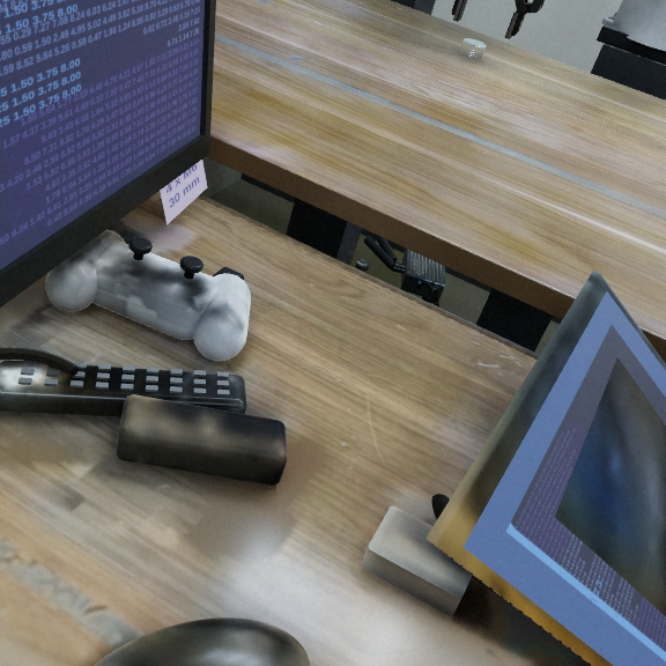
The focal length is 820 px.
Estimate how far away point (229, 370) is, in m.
0.618
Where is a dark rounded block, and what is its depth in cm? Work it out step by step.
Position in the image: (140, 423)
Edge pixels: (120, 426), (286, 454)
Apparent size = √((286 − 120)² + (454 − 426)²) = 168 px
Real size ≈ 10.6 cm
Depth = focal length × real size / apparent size = 820 × 10.6 / 168 = 51.7 cm
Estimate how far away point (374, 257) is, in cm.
246.2
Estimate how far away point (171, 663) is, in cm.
38.2
